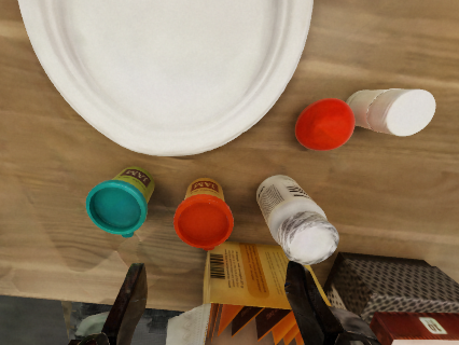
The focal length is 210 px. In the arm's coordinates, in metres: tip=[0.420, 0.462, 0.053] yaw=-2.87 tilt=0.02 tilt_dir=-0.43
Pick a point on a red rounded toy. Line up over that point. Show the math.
Red rounded toy: pixel (333, 130)
Spot straight below the gripper: (213, 209)
Offset right in the image ≈ 0.092 m
Offset up in the image ≈ 0.066 m
Image right, in the arm's axes = (cos(yaw), sin(yaw)) = (cos(-2.87), sin(-2.87)) = (-0.963, -0.268)
Image up, in the arm's axes = (-sin(yaw), cos(yaw)) = (0.268, -0.963)
Move = offset right * image right + offset up * image up = 0.092 * (-0.963, -0.268) + 0.066 * (0.268, -0.963) = (-0.071, -0.088) m
New position = tip + move = (0.420, 0.462) + (-0.071, -0.088) = (0.349, 0.374) m
Distance to move = sqrt((-0.071)^2 + (-0.088)^2) = 0.113 m
Lined up to begin with (within 0.02 m)? 0.113 >= 0.02, so no
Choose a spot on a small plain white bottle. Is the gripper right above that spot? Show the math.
Small plain white bottle: pixel (364, 97)
Spot straight below the gripper: (213, 209)
Offset right in the image ≈ 0.125 m
Offset up in the image ≈ 0.090 m
Image right, in the arm's axes = (cos(yaw), sin(yaw)) = (cos(-2.87), sin(-2.87)) = (-0.963, -0.268)
Image up, in the arm's axes = (-sin(yaw), cos(yaw)) = (0.268, -0.963)
Move = offset right * image right + offset up * image up = 0.125 * (-0.963, -0.268) + 0.090 * (0.268, -0.963) = (-0.096, -0.120) m
New position = tip + move = (0.420, 0.462) + (-0.096, -0.120) = (0.324, 0.342) m
Distance to move = sqrt((-0.096)^2 + (-0.120)^2) = 0.154 m
Lined up (within 0.02 m)? 0.154 >= 0.02, so no
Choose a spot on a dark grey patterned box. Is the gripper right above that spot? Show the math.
Dark grey patterned box: pixel (379, 288)
Spot straight below the gripper: (213, 209)
Offset right in the image ≈ 0.165 m
Offset up in the image ≈ -0.086 m
Image right, in the arm's axes = (cos(yaw), sin(yaw)) = (cos(-2.87), sin(-2.87)) = (-0.963, -0.268)
Image up, in the arm's axes = (-sin(yaw), cos(yaw)) = (0.268, -0.963)
Move = offset right * image right + offset up * image up = 0.165 * (-0.963, -0.268) + (-0.086) * (0.268, -0.963) = (-0.182, 0.039) m
New position = tip + move = (0.420, 0.462) + (-0.182, 0.039) = (0.238, 0.501) m
Distance to move = sqrt((-0.182)^2 + 0.039^2) = 0.186 m
Lined up (within 0.02 m)? 0.186 >= 0.02, so no
